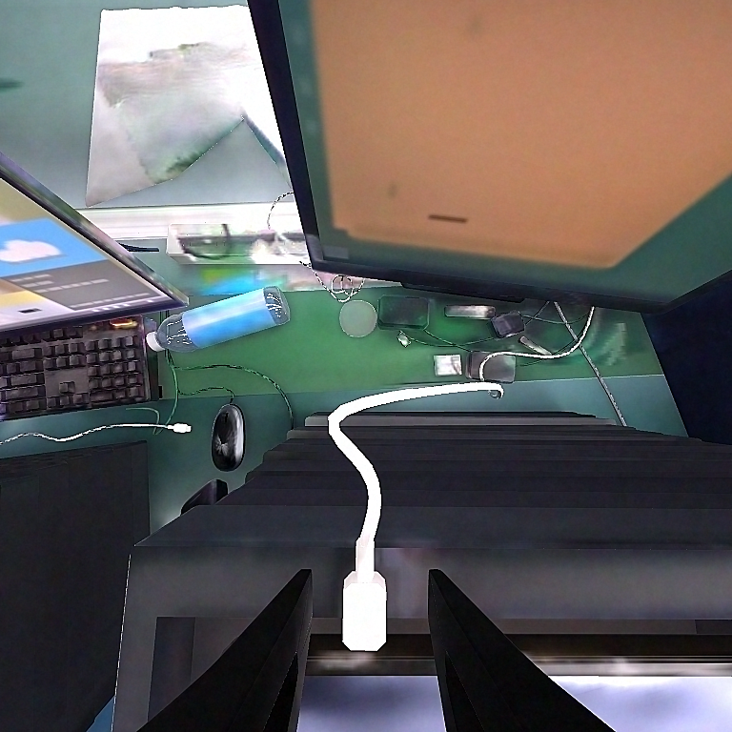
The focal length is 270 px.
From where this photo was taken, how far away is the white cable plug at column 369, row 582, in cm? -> 7.8
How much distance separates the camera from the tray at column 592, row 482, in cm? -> 16.3
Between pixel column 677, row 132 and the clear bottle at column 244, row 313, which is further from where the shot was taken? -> clear bottle at column 244, row 313
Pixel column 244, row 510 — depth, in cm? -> 10.9
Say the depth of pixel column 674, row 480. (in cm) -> 16.8
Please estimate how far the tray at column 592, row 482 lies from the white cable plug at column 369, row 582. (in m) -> 0.162
